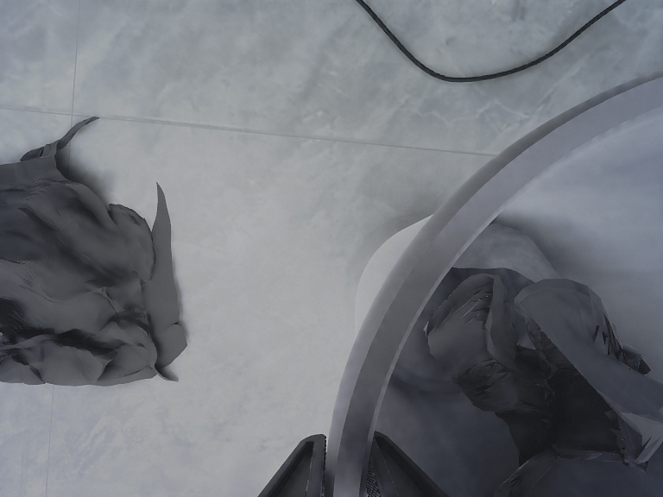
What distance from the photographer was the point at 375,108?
0.426 m

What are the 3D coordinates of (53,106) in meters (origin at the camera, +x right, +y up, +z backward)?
(-0.353, 0.181, -0.423)

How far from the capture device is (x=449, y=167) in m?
0.429

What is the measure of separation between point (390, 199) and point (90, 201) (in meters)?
0.377

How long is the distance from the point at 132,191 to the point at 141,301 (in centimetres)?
14.2

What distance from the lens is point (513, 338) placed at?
21.2 centimetres

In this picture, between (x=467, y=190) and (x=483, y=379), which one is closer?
(x=467, y=190)

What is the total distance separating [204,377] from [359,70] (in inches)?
17.53

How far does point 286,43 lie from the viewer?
16.64 inches

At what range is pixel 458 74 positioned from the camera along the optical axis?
42.5 cm

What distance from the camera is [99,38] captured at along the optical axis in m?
0.421

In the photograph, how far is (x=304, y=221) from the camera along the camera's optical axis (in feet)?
1.411

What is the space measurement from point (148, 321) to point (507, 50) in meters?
0.573

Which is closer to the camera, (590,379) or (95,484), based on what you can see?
(590,379)

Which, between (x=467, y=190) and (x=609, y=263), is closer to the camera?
(x=467, y=190)

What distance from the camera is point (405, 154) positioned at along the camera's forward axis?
1.404 feet

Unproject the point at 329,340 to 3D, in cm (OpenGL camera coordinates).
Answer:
(-0.3, -12.0, -43.5)
